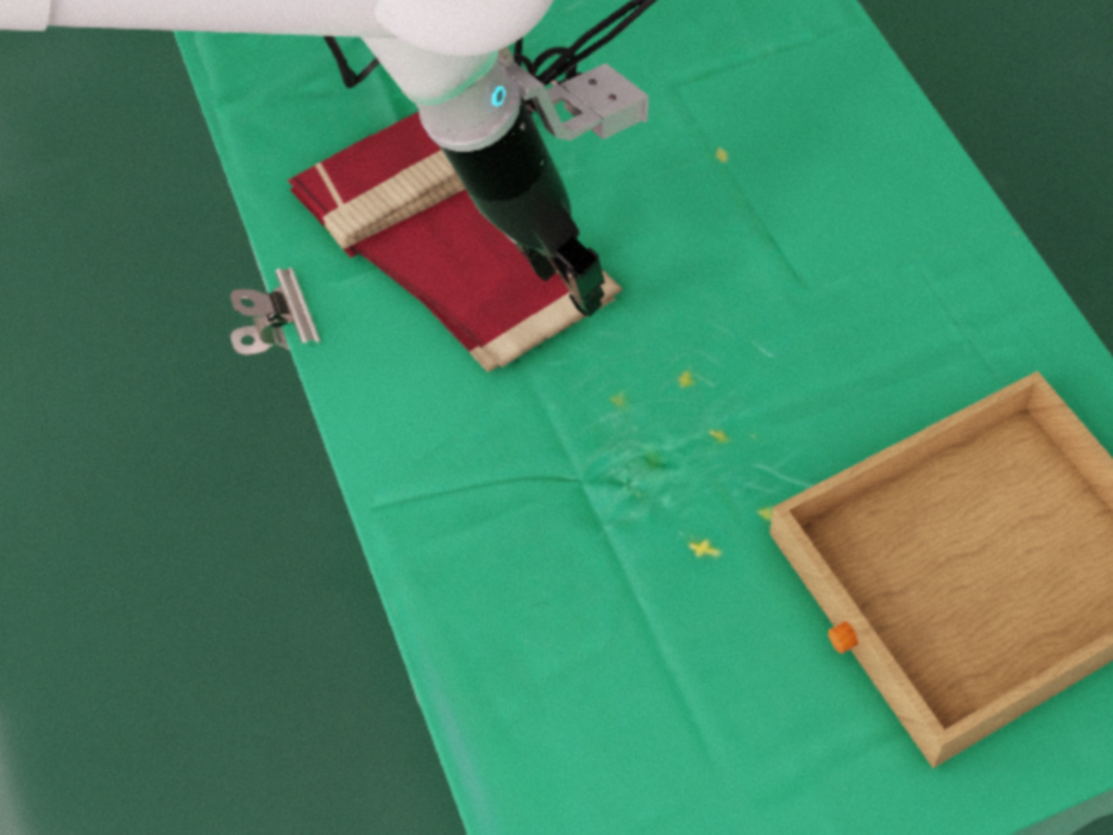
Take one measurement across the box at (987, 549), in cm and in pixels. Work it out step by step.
Physical size ≈ 20.8 cm
Edge pixels: (917, 433), (1069, 686)
Size in the image = √((1069 − 917)² + (686 − 433)²) = 295 px
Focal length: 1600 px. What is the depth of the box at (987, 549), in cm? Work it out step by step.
Distance = focal length × physical size ÷ size in the image = 1600 × 20.8 ÷ 295 = 112.8 cm
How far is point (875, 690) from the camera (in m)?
1.084
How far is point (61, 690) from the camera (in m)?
1.793
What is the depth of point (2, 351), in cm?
206.1
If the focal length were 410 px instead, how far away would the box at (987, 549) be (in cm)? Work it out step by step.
Distance = focal length × physical size ÷ size in the image = 410 × 20.8 ÷ 295 = 28.9 cm
